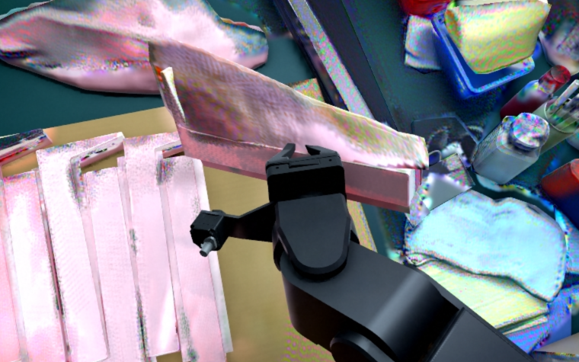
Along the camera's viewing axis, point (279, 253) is 0.371 m out.
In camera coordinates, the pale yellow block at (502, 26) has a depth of 0.793 m.
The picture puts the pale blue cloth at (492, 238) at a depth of 0.732 m.
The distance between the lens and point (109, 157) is 0.654 m.
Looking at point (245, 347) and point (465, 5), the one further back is point (465, 5).
